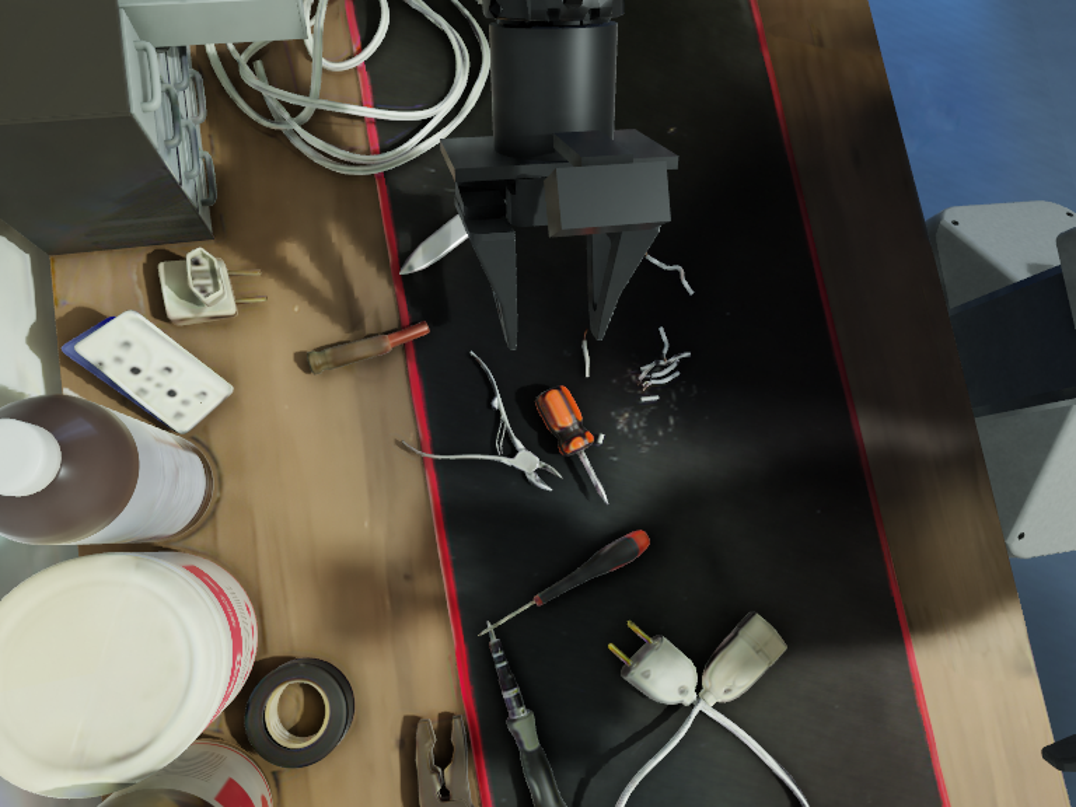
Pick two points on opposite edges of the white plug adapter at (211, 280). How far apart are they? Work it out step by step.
Real size: about 4.2 cm
Endpoints: (206, 252), (219, 319)
Size in the image = sqrt((219 - 206)^2 + (319 - 252)^2) = 68 px
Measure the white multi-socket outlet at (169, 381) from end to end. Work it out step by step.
Real size: about 8.2 cm
Endpoints: (92, 327), (212, 411)
Size in the image = sqrt((212 - 92)^2 + (411 - 327)^2) = 146 px
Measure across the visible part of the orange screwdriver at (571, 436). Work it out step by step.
Real size: about 8.4 cm
Endpoints: (547, 389), (607, 505)
Size in the image = sqrt((607 - 547)^2 + (505 - 389)^2) = 131 px
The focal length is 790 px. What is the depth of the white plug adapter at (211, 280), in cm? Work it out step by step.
Depth = focal length * real size / size in the image = 790 * 4.2 / 68 = 48.8 cm
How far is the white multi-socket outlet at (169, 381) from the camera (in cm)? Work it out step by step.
Depth = focal length * real size / size in the image = 790 * 8.2 / 146 = 44.4 cm
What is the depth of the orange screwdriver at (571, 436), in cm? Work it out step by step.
Depth = focal length * real size / size in the image = 790 * 8.4 / 131 = 50.7 cm
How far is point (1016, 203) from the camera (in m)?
1.115
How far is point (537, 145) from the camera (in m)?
0.351
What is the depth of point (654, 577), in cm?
51.9
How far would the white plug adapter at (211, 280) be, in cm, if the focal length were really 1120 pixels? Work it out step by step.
Depth = focal length * real size / size in the image = 1120 * 4.2 / 68 = 69.2 cm
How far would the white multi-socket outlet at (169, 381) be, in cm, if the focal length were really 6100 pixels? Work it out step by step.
Depth = focal length * real size / size in the image = 6100 * 8.2 / 146 = 342.6 cm
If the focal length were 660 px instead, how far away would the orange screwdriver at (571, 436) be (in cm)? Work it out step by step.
Depth = focal length * real size / size in the image = 660 * 8.4 / 131 = 42.3 cm
